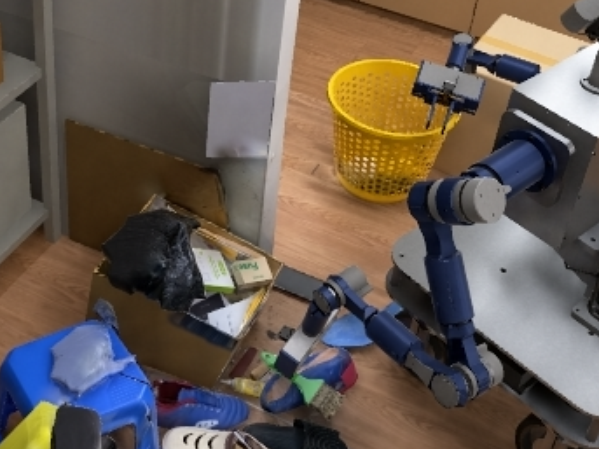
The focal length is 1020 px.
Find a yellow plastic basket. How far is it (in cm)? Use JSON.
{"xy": [390, 152], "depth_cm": 262.6}
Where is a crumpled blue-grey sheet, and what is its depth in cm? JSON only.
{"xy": [72, 355], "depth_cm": 191.5}
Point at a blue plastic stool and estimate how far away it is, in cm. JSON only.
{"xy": [18, 376], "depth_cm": 190.8}
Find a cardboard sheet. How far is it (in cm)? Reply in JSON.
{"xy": [124, 179], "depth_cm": 239.6}
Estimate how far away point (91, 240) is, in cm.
256.5
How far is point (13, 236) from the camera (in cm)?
244.3
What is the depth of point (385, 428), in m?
2.19
